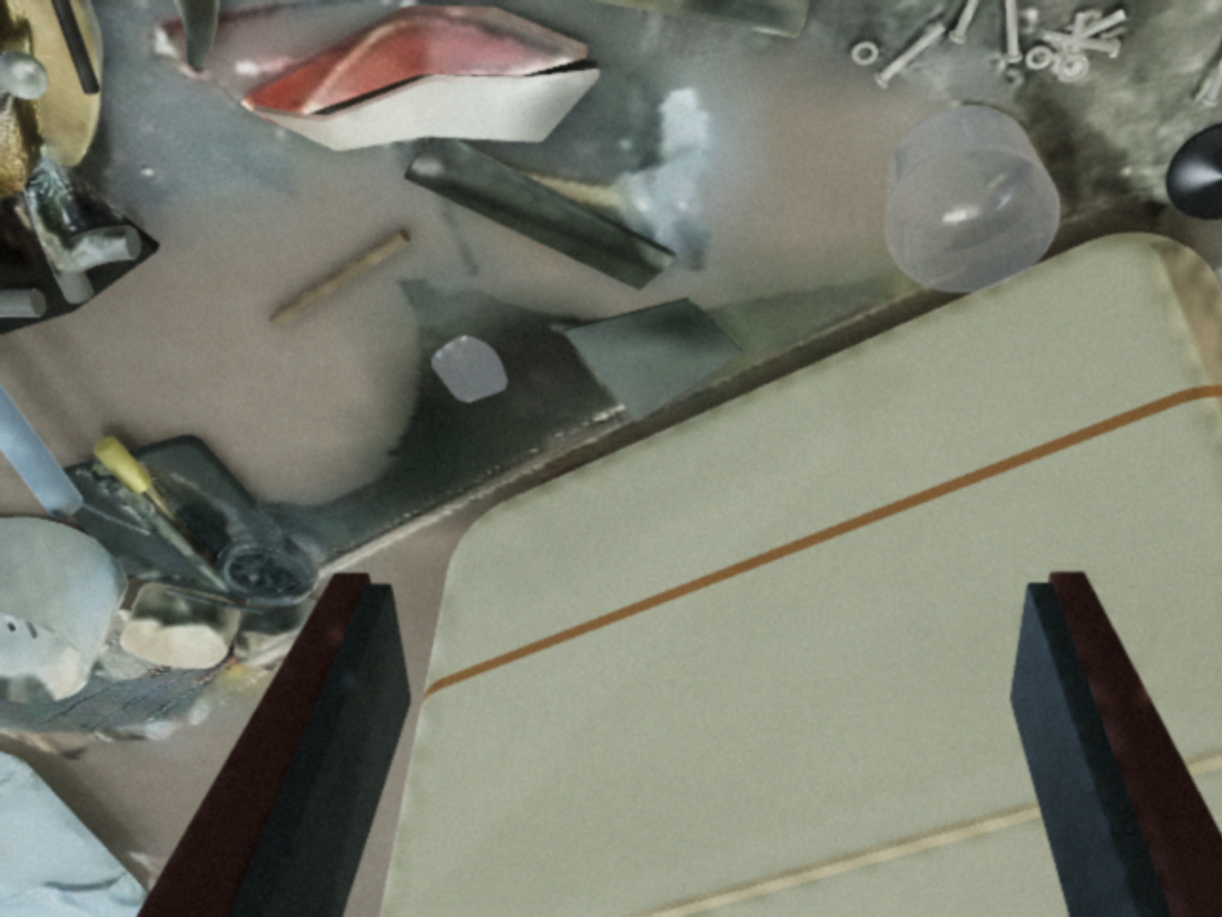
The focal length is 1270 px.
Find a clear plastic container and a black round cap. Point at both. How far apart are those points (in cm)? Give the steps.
Clear plastic container: at (936, 224), depth ≈ 54.0 cm
Black round cap: at (1215, 165), depth ≈ 51.6 cm
Difference across the image ≈ 11.2 cm
Depth difference = 54.0 − 51.6 = 2.4 cm
Total distance = √(difference across the image² + depth difference²) = √(11.2² + 2.4²) = 11.5 cm
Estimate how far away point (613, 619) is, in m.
0.538
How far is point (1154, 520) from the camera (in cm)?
42.3
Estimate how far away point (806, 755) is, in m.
0.440
